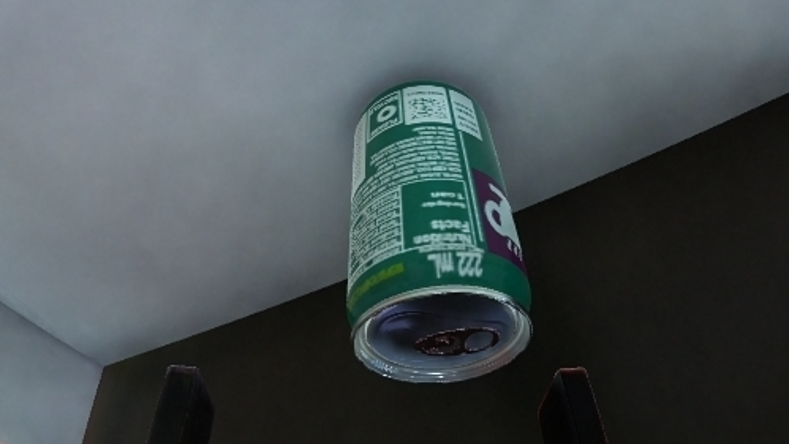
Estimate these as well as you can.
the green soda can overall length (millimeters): 110
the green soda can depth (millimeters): 168
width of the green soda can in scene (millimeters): 51
